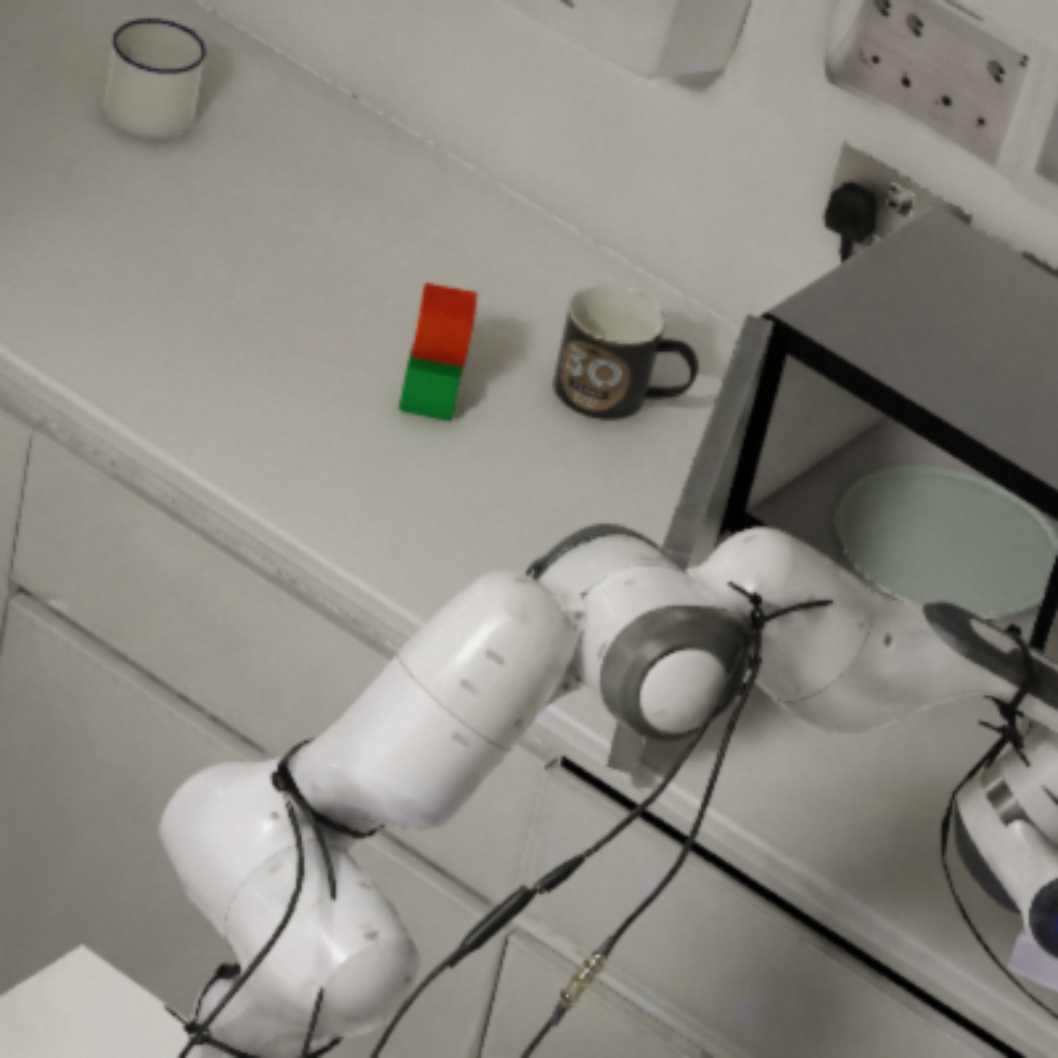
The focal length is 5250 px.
Q: How far into the scene is the microwave, counting from the camera? Reply in plain English.
A: The microwave sits 4.69 metres from the camera.
Q: Width of the enamel mug seen at <146, 62> greater than 0.13 metres? Write 1 for yes and 0 for no.
A: 0
Q: How wide should I open the fingers to get around the black mug seen at <612, 342>? Reply in plain English.
A: For the black mug seen at <612, 342>, the width is 0.13 metres.
